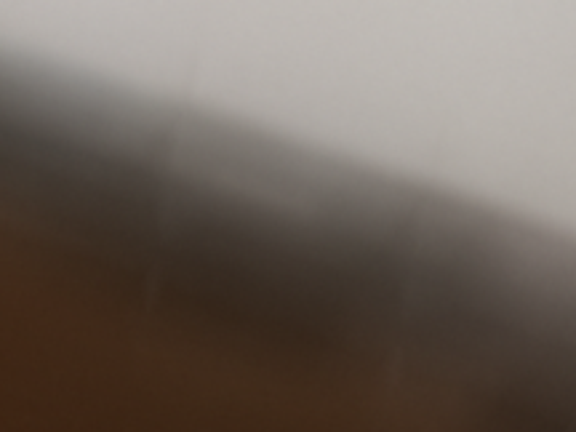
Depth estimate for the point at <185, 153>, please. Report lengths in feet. 8
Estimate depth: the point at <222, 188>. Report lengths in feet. 8
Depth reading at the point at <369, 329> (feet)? 8
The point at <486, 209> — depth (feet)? 7
